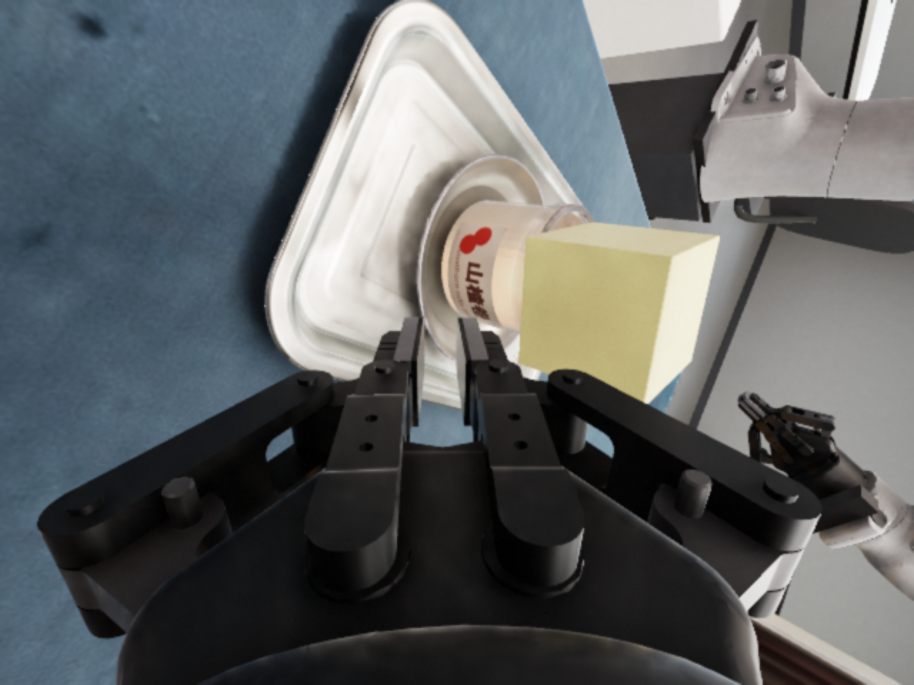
aim check on the clear jar near column 469, row 259, tolerance 0.0076 m
Yes or no? No
Looking at the fingertips, which is closer: the surface at column 316, row 132 or the yellow cube? The yellow cube
Check: the surface at column 479, row 20 lies to the left of the end effector? Yes or no? No
How should I move — left/right, up/down — so the gripper aims at the surface at column 222, row 391? Left by 0.099 m; down by 0.036 m
